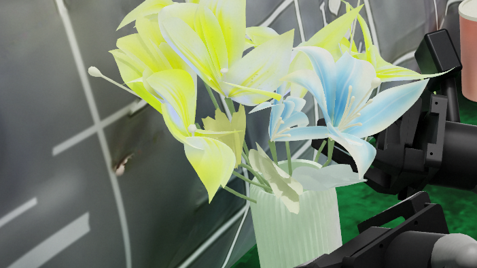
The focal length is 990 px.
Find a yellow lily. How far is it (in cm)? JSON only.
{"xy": [196, 39], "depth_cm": 76.4}
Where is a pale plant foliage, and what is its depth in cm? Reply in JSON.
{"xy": [333, 171], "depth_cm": 78.5}
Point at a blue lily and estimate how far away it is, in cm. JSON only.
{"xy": [331, 88], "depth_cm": 77.7}
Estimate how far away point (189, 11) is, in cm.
77.0
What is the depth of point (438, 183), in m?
0.859
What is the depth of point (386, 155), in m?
0.828
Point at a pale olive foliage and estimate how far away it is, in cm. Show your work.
Position in the image: (280, 188)
Opposite edges: (251, 149), (299, 202)
Apparent size = √((299 − 251)² + (202 − 149)²) = 72 px
Real size ≈ 5.7 cm
Depth = focal length × real size / apparent size = 990 × 5.7 / 72 = 78.4 cm
